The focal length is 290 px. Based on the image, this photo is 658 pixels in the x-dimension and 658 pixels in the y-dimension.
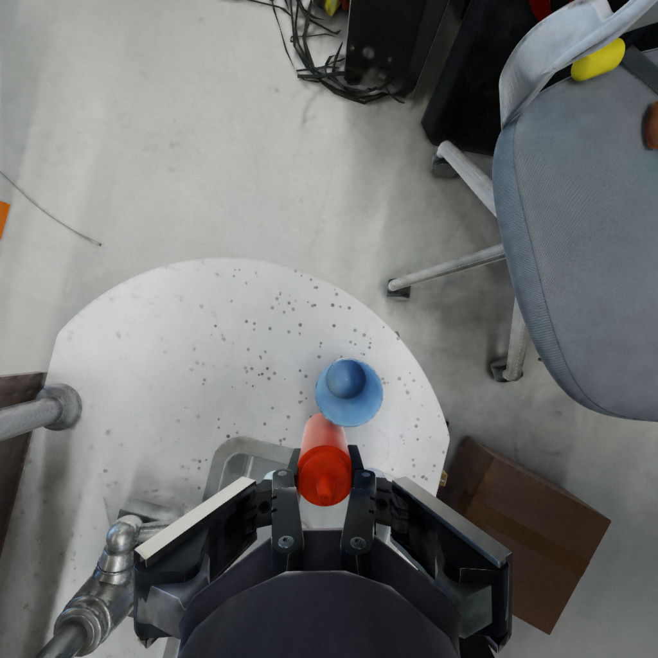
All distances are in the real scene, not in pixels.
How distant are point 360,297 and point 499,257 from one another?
1.146ft

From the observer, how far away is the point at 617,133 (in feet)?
1.253

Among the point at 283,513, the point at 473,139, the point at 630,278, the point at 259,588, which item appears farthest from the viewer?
the point at 473,139

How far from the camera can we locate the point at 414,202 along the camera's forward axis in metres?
0.834

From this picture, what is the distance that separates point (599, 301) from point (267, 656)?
0.485 m

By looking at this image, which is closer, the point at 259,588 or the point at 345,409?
the point at 259,588

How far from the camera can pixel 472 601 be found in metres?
0.095

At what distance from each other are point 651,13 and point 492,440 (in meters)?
0.831

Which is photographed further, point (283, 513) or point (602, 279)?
point (602, 279)

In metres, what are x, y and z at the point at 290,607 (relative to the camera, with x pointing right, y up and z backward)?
(-0.008, -0.057, -0.060)

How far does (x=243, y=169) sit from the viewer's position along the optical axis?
2.775ft

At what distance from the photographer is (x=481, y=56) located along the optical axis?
0.581 meters

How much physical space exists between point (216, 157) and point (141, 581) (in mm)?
983

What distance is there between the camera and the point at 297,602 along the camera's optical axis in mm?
61

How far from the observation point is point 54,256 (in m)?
0.856

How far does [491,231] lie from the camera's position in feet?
2.715

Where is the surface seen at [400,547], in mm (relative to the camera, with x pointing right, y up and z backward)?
(35, -106, -143)
